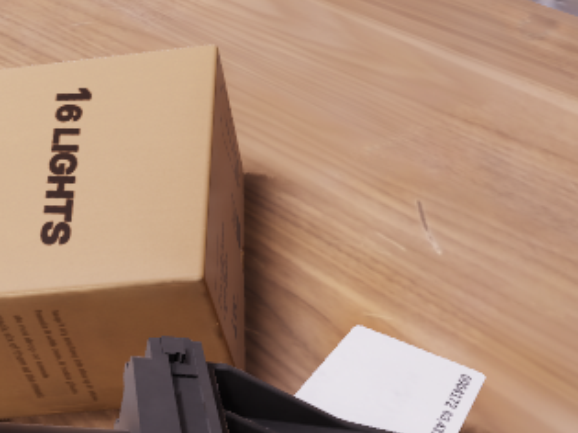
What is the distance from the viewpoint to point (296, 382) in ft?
1.475

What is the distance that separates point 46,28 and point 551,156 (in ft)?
1.134

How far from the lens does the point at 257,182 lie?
0.541m

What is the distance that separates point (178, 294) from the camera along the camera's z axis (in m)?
0.388

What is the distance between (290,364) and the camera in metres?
0.457

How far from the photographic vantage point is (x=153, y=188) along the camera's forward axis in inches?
16.36

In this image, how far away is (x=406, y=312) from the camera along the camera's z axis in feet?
1.541

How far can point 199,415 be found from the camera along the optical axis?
0.871 ft

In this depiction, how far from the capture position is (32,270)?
39.2cm

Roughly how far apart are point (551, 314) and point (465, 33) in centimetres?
21.8

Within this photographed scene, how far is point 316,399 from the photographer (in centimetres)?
34.6

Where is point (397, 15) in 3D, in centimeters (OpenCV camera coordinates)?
(6.8, -12.7, 63.2)

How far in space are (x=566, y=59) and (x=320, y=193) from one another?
173 millimetres

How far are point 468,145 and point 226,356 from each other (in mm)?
200

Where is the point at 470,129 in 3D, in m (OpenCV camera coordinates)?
(0.100, -0.048, 0.552)

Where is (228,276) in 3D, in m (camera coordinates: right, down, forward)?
(-0.027, 0.026, 0.439)
